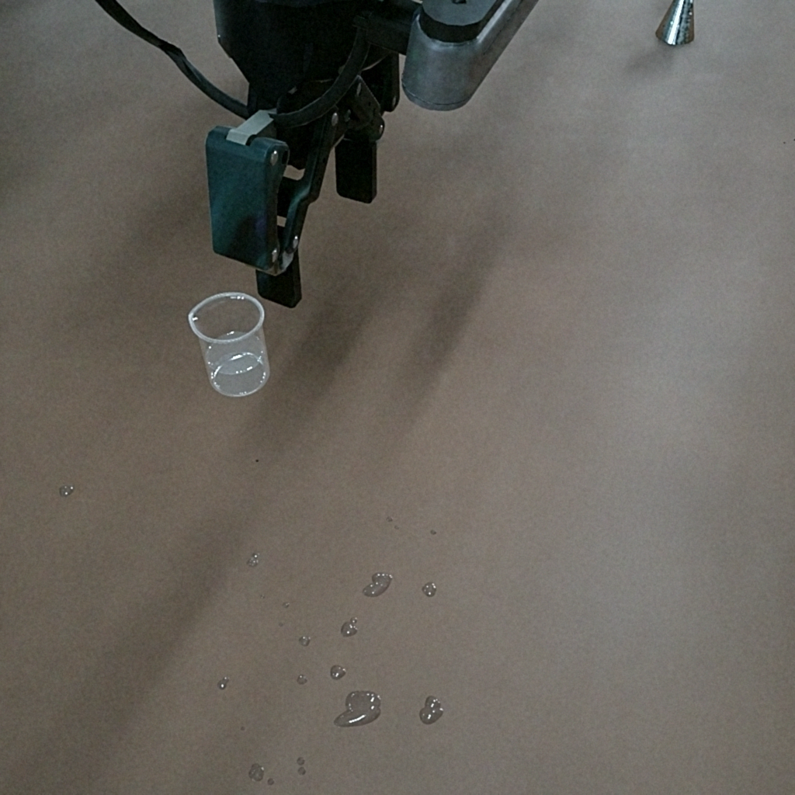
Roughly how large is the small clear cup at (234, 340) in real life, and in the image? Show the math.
Physical size ~ 7.3 cm
Edge pixels: (219, 294), (252, 393)
Apparent size = sqrt((252 - 219)**2 + (393 - 294)**2) = 104 px
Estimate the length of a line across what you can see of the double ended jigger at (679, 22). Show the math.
Physical size ~ 3.5 cm
Edge pixels: (660, 22), (693, 22)
Apparent size = 693 - 660 = 33 px
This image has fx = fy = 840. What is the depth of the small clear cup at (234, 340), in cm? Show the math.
Distance from the camera = focal length * physical size / apparent size = 840 * 7.3 / 104 = 59.0 cm
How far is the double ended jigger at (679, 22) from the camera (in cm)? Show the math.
Distance from the camera = focal length * physical size / apparent size = 840 * 3.5 / 33 = 89.1 cm
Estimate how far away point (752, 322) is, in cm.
64.9
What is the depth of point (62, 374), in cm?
61.5
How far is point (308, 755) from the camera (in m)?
0.437
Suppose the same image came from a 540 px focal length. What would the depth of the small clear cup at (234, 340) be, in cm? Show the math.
Distance from the camera = focal length * physical size / apparent size = 540 * 7.3 / 104 = 37.9 cm
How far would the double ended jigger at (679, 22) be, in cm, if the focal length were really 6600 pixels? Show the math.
Distance from the camera = focal length * physical size / apparent size = 6600 * 3.5 / 33 = 700.0 cm
